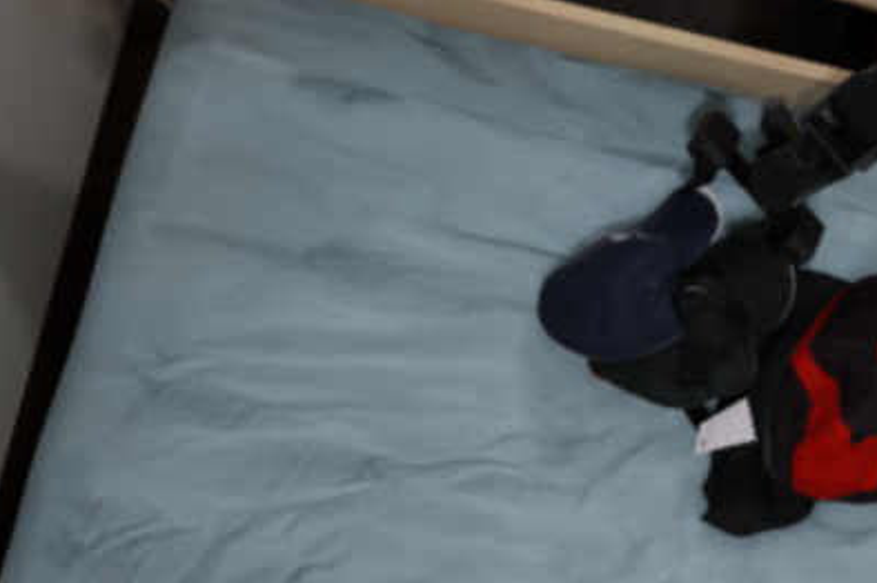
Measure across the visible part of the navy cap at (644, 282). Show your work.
True size: about 21.0 cm
Opposite edges: (556, 342), (716, 235)
Apparent size = sqrt((716 - 556)^2 + (342 - 235)^2) = 192 px
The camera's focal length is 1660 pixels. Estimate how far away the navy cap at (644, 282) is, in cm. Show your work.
Depth = focal length * true size / apparent size = 1660 * 21.0 / 192 = 181.6 cm
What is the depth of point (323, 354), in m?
1.973
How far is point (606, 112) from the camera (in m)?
1.931
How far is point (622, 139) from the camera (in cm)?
192.6
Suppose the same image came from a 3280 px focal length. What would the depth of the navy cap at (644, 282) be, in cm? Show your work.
Depth = focal length * true size / apparent size = 3280 * 21.0 / 192 = 358.8 cm
